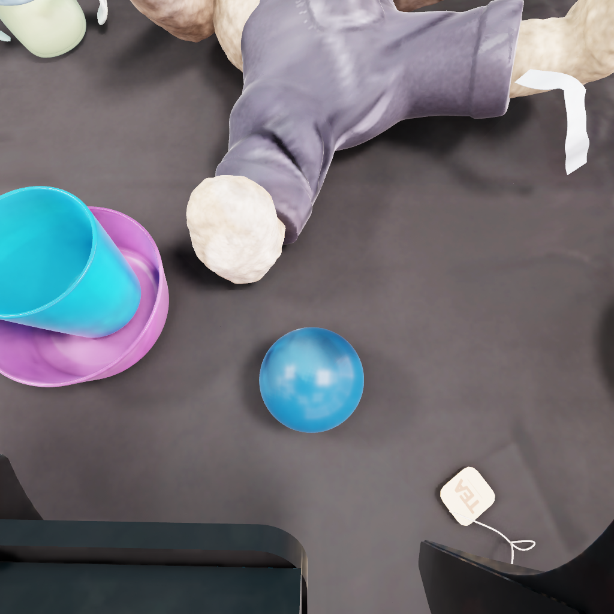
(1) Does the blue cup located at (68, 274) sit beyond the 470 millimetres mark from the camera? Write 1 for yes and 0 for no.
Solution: 0
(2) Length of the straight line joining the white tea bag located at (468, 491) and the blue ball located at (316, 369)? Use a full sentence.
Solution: The Euclidean distance from the white tea bag located at (468, 491) to the blue ball located at (316, 369) measures 126 millimetres.
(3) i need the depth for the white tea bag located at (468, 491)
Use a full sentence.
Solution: Relative to the camera, the white tea bag located at (468, 491) sits at a depth of 245 millimetres.
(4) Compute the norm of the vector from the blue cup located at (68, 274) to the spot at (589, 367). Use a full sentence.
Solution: Measured in 3D, the distance from the blue cup located at (68, 274) to the spot at (589, 367) is 363 millimetres.
